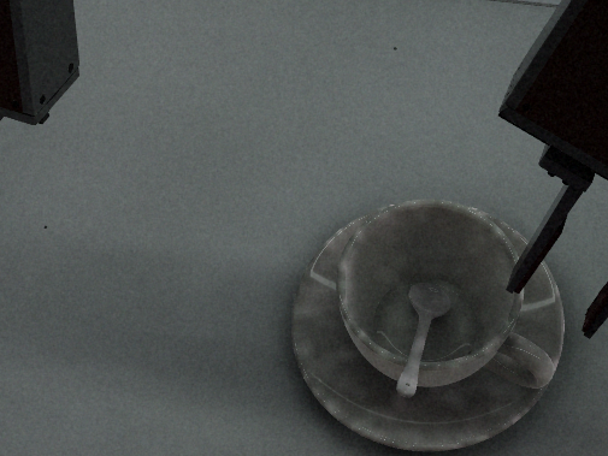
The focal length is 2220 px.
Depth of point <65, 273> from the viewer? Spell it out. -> One hundred twenty-six centimetres.
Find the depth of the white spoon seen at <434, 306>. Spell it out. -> One hundred twenty-one centimetres.
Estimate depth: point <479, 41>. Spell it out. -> One hundred thirty-two centimetres.
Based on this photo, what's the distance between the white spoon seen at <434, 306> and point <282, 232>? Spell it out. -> Eleven centimetres.
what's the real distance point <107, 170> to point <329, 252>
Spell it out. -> Fifteen centimetres.
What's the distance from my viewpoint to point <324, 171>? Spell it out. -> One hundred twenty-eight centimetres.
